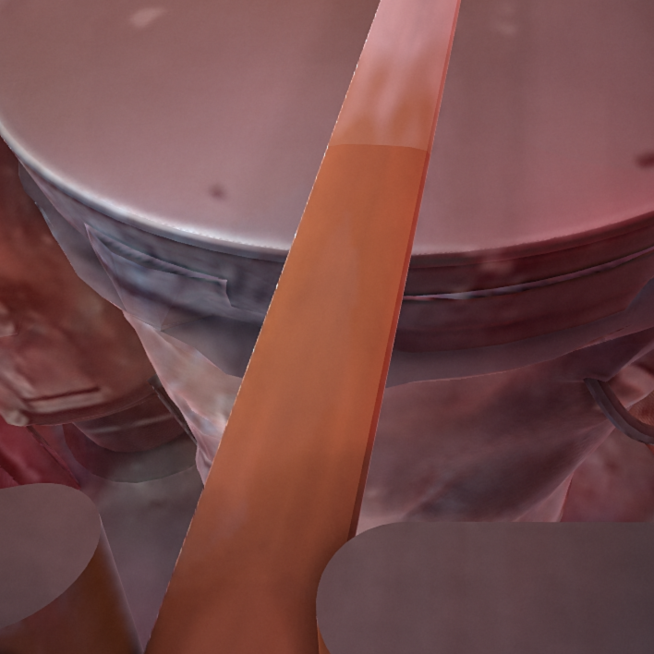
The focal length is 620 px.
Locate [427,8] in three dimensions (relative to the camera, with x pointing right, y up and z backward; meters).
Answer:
(0.029, 0.090, -0.176)

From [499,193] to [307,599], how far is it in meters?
0.147

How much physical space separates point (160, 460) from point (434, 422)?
2.624 ft

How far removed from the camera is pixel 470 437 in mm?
310

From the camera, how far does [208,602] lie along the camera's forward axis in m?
0.085

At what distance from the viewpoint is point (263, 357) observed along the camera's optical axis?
0.110m

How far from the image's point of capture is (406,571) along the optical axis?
67 millimetres

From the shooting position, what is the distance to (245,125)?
0.736ft

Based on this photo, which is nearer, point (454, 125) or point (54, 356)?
point (454, 125)

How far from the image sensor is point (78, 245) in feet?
0.865

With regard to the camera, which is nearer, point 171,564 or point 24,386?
point 24,386

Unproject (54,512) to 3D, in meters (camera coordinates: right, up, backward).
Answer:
(-0.033, -0.023, -0.076)

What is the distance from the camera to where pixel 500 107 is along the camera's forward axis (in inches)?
8.61

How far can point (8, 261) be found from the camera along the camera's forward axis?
0.540m

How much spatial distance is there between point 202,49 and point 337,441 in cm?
21.2

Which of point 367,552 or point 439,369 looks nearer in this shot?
point 367,552

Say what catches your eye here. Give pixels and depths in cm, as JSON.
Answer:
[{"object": "long wooden stick", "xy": [316, 480], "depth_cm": 9.4}]

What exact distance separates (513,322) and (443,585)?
152 millimetres
